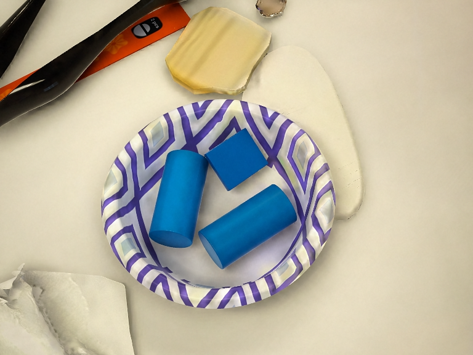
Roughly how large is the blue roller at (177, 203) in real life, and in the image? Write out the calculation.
Real size ~ 6.6 cm
Endpoints: (168, 246), (190, 151)
Size in the image = sqrt((190 - 168)**2 + (246 - 151)**2) = 98 px
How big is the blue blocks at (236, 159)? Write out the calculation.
Real size ~ 3.0 cm
Endpoints: (224, 140), (248, 177)
Size in the image = sqrt((248 - 224)**2 + (177 - 140)**2) = 44 px
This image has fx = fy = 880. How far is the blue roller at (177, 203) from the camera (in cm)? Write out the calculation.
Distance = focal length * real size / size in the image = 880 * 6.6 / 98 = 59.3 cm
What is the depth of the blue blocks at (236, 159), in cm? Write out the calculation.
Distance = focal length * real size / size in the image = 880 * 3.0 / 44 = 60.0 cm
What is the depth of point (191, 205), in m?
0.58
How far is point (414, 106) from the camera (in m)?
0.65
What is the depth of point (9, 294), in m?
0.55
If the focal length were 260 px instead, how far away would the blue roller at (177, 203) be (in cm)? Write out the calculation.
Distance = focal length * real size / size in the image = 260 * 6.6 / 98 = 17.5 cm
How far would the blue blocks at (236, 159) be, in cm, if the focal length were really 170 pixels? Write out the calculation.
Distance = focal length * real size / size in the image = 170 * 3.0 / 44 = 11.6 cm
